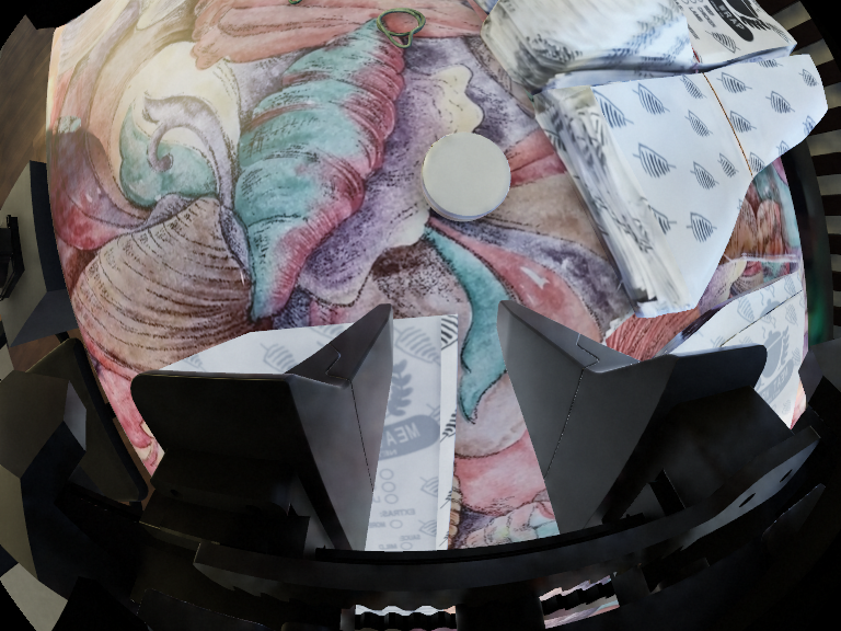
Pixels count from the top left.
- Which way is the spot at (163, 354) from the fingertips, left or right, and how far, in millimetres?
= left: 166
- In the wrist camera's image, what's the vertical gap between the spot at (163, 354) and the gripper's pointing direction, in millimetres?
= down: 48
- How far is the spot at (279, 147) displaced vertically from the end effector's aim, in the end effector frame, in millimetres?
= up: 58
- Say how far the tool tip is from the spot at (233, 351). (Unit: millimetres) Digits only.
= 125
- Is the gripper going to be short of the spot at (163, 354) even after moving 60 mm in the direction it points?
= No
- The spot at (279, 147) is on the left or the right of the end effector?
= left
